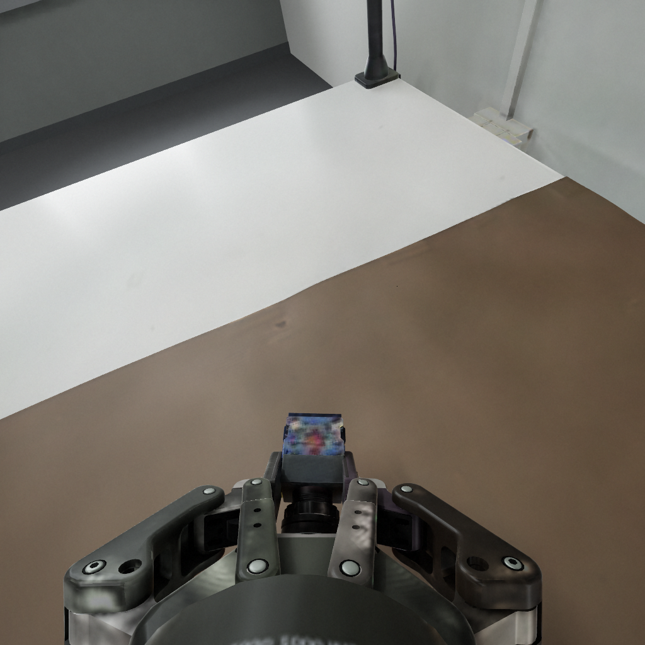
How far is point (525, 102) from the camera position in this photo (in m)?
1.120

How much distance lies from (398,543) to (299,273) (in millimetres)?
332

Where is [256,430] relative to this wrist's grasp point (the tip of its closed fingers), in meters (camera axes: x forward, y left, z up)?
(0.126, 0.055, -0.018)

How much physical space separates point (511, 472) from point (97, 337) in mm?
454

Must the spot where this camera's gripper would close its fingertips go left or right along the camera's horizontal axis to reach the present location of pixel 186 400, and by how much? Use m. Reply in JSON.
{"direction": "left", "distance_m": 0.131}

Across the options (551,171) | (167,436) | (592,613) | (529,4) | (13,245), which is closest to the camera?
(592,613)

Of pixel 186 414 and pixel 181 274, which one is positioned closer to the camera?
pixel 186 414

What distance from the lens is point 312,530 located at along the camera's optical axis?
0.157 meters

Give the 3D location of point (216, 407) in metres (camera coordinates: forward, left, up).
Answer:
(0.340, 0.102, -0.083)

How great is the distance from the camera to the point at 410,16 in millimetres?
1443

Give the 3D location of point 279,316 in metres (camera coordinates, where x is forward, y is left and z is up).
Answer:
(0.388, 0.047, 0.007)

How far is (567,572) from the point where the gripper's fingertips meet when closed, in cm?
19.0

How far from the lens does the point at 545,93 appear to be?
3.433 ft

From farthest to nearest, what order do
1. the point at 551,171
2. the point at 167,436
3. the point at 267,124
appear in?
the point at 267,124 > the point at 551,171 > the point at 167,436

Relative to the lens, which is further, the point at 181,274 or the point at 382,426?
the point at 181,274

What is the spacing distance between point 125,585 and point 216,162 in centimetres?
64.5

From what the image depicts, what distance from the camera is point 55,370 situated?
404mm

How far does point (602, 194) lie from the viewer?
1014mm

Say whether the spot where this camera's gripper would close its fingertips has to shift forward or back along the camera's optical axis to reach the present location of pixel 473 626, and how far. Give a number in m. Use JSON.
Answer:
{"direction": "back", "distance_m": 0.105}

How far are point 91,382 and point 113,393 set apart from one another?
0.119ft

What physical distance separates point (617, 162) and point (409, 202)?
86.5 centimetres

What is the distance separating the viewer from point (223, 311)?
0.414 metres

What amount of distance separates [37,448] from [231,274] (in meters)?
0.269

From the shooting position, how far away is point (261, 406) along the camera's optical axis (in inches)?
13.12

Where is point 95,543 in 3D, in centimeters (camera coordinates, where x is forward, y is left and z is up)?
(28.8, 18.6, -18.2)

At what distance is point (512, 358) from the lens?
320 millimetres

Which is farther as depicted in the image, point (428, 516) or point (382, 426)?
point (382, 426)
